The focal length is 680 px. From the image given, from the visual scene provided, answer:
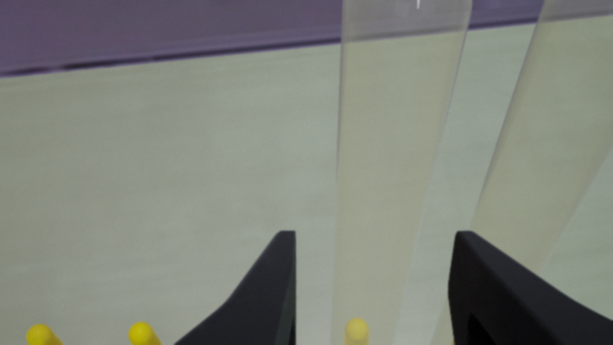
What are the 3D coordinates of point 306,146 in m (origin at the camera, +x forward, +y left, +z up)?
(0.351, 0.000, 0.014)

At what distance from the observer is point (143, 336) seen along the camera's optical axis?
0.20m

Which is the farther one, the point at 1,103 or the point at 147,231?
the point at 1,103

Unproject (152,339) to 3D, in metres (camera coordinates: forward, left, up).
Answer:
(0.205, 0.046, -0.050)

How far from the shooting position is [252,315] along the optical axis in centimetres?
8.0

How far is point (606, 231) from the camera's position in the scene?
31.8 cm

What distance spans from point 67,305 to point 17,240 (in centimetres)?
4.5

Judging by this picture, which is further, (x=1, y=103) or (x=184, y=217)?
(x=1, y=103)

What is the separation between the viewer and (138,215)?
0.33 metres

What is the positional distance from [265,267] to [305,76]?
291 millimetres

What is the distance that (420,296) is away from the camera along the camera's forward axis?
0.30 m

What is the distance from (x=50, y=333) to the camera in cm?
20.5

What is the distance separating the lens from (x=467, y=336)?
0.11m

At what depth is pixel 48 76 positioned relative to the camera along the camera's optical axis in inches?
15.11

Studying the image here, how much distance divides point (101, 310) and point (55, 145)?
0.10 metres

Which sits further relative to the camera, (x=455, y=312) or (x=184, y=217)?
(x=184, y=217)

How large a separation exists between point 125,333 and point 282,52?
0.18 metres

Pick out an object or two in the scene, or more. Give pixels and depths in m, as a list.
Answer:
- clear empty test tube [373, 235]: 0.139 m
